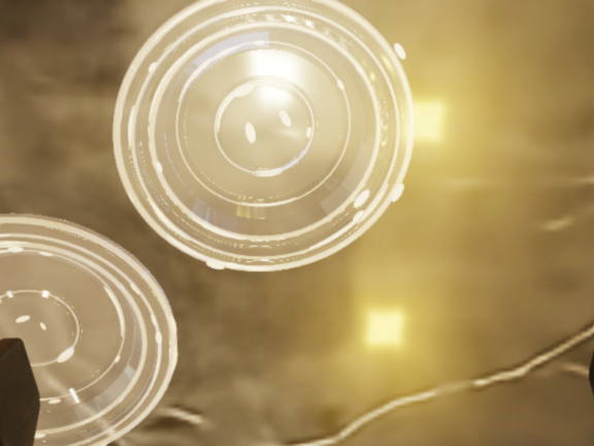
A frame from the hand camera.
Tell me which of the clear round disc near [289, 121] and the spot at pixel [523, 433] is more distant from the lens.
spot at pixel [523, 433]
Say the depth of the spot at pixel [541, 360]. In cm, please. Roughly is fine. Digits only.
28
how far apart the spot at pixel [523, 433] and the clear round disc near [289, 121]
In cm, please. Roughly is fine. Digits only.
17
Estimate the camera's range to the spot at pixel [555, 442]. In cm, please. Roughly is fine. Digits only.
30
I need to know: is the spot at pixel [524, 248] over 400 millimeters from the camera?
No.
